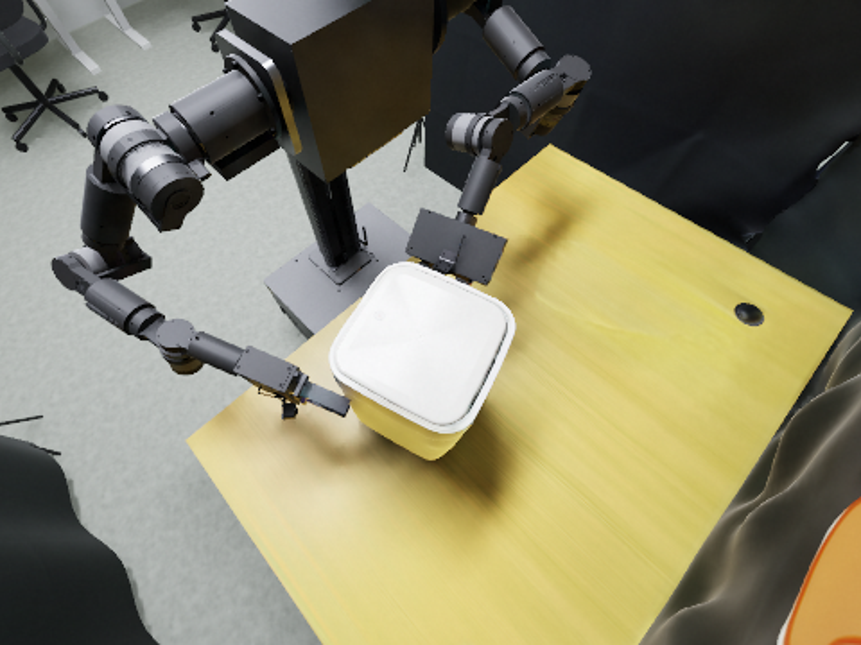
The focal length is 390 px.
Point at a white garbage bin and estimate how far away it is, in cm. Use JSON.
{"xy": [413, 357], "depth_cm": 53.7}
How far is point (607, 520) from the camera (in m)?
0.69
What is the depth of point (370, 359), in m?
0.54
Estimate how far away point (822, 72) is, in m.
0.86
